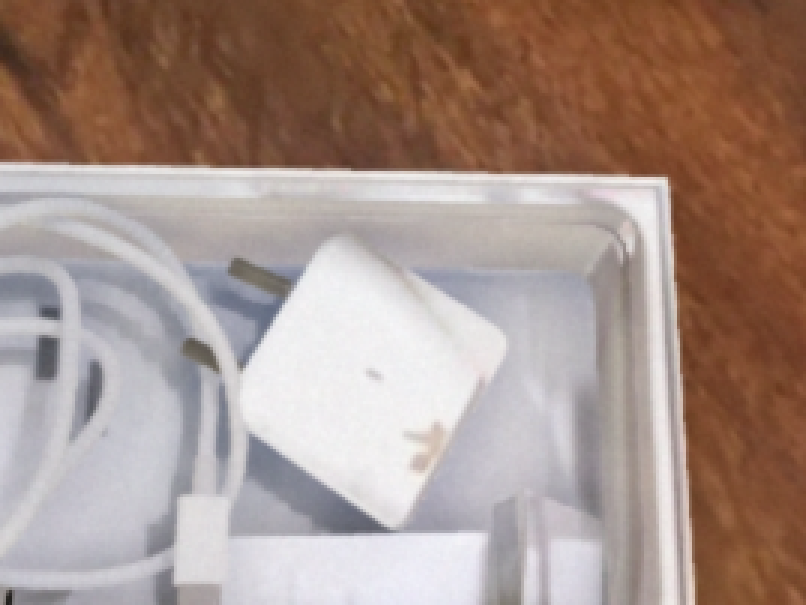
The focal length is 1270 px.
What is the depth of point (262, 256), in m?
0.274
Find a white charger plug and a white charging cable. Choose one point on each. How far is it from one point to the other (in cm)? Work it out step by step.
White charger plug: at (346, 372), depth ≈ 25.0 cm
White charging cable: at (196, 552), depth ≈ 24.1 cm
Gap in the image plane ≈ 4.4 cm
Depth gap = 25.0 - 24.1 = 0.9 cm
Distance = √(gap in the image plane² + depth gap²) = √(4.4² + 0.9²) = 4.5 cm
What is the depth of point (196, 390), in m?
0.273
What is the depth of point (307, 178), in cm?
24.1
